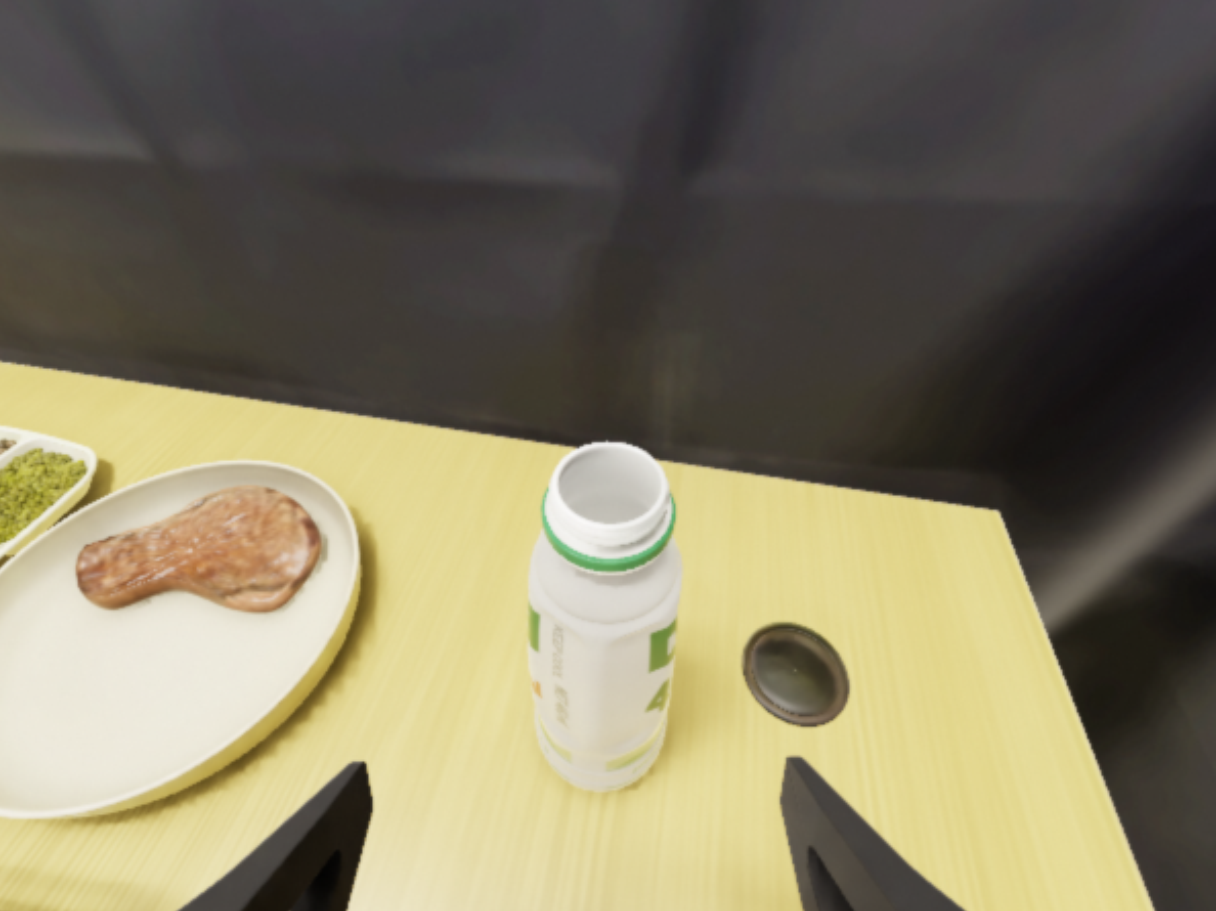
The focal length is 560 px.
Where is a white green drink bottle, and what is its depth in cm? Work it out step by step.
Position in the image: (602, 621)
Edges: (528, 617), (677, 617)
Apparent size = 677 - 528 = 149 px
Physical size ~ 5.0 cm
Distance = focal length * physical size / apparent size = 560 * 5.0 / 149 = 18.8 cm
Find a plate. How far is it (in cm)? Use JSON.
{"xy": [109, 692], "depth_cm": 30.7}
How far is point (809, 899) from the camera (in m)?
0.103
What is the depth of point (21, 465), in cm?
41.2
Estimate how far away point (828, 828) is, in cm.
9.5
